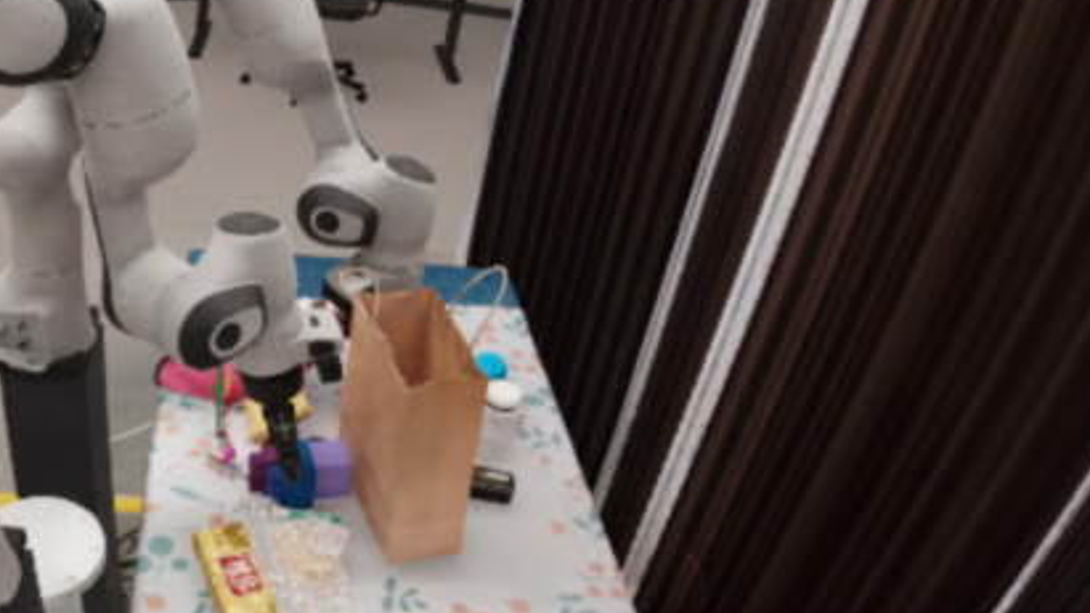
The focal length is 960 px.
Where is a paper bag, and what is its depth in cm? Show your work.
Location: (412, 484)
Endpoints: (423, 289), (423, 559)
Span in pixels = 559 - 289 = 270 px
Physical span ~ 34.1 cm
Distance = focal length * physical span / span in pixels = 960 * 34.1 / 270 = 121.2 cm
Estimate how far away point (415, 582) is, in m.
1.153
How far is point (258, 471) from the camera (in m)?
1.179
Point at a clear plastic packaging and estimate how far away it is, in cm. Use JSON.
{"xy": [263, 508], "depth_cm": 114.3}
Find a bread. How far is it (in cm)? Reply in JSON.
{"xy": [303, 555], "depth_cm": 108.0}
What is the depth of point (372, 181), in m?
1.184
